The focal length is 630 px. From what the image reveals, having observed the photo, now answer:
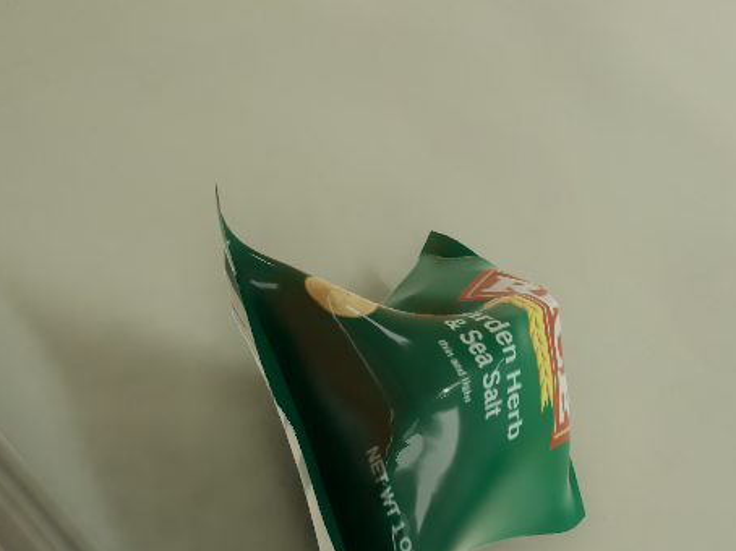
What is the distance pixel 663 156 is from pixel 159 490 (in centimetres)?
41.0

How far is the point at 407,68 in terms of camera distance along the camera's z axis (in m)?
0.398

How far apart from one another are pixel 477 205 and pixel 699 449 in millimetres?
161

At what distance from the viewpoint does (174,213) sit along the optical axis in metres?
0.260

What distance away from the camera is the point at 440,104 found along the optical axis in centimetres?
38.6

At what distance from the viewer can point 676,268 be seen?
37.0 cm

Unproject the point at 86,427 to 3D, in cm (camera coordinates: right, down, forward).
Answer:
(-8.6, 4.7, 19.3)

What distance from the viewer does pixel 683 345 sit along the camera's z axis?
1.068 feet

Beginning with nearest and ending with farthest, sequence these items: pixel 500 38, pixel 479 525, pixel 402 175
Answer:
pixel 479 525 → pixel 402 175 → pixel 500 38

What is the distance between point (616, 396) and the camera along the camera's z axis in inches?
11.19

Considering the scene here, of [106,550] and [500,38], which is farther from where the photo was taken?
[500,38]

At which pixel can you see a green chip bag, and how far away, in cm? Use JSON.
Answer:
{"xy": [470, 412], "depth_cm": 15.2}

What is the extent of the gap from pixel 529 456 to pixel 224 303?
0.127 m

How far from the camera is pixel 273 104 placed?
1.075ft

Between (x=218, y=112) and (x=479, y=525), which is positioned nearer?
(x=479, y=525)

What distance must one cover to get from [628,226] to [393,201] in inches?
6.21

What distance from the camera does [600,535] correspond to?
23.3cm

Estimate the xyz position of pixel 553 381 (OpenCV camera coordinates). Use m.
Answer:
(0.055, 0.032, 0.183)
